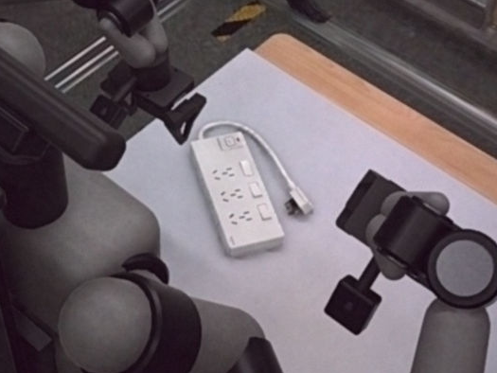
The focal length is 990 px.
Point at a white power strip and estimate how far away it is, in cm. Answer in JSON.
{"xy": [239, 230], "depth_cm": 145.8}
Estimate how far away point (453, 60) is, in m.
2.636
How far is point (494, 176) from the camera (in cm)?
160.9
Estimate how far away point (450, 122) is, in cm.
249.1
